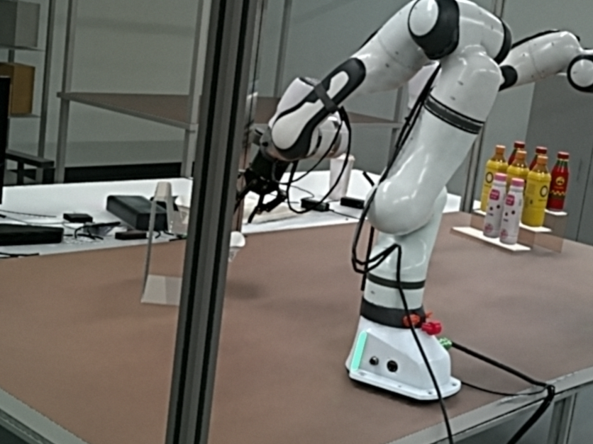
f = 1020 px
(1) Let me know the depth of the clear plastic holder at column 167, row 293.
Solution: Looks like 7.7 ft.
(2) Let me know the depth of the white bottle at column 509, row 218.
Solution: Looks like 10.6 ft.
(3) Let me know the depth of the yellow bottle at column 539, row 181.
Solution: Looks like 10.6 ft.
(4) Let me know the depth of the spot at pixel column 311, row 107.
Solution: Looks like 6.5 ft.
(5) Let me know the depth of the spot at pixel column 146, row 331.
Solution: Looks like 6.8 ft.
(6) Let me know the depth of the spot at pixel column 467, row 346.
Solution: Looks like 7.3 ft.
